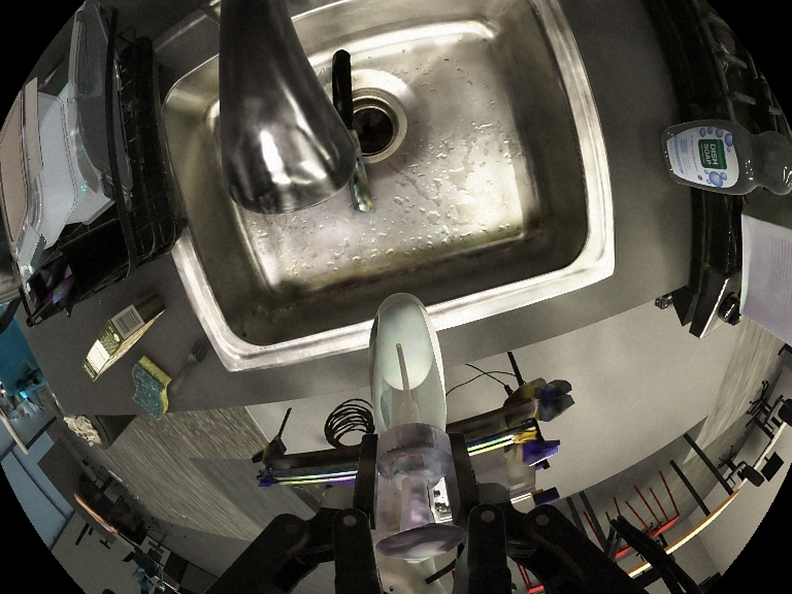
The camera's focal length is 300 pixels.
The clear dish soap bottle near 693,165 sits on which side of the fingers, left or right? Use a full sentence.
Answer:
To reach the clear dish soap bottle near 693,165, the hand has to go right.
how far is the tap spout near 262,108 off the gripper centerline, left or right? Use a full sentence.
Answer:
Relative to the jaws, the side-to-side position of the tap spout near 262,108 is 60 millimetres left.
I need to center on the dish rack near 111,154. Shift left or right? Use a full sentence.
Answer:
With the gripper as reference, the dish rack near 111,154 sits to the left.
Quick check: fingertips to the dish rack near 111,154, along the approach axis, how far? Use a full sentence.
Answer:
Only counting the approach direction, the dish rack near 111,154 is forward of the fingertip plane by 87 millimetres.
What planar move lines the claw up with the clear pump bottle near 408,386, no forward motion? Use a full sentence.
Answer:
You point straight at the clear pump bottle near 408,386 after moving 2 millimetres left and 31 millimetres up.
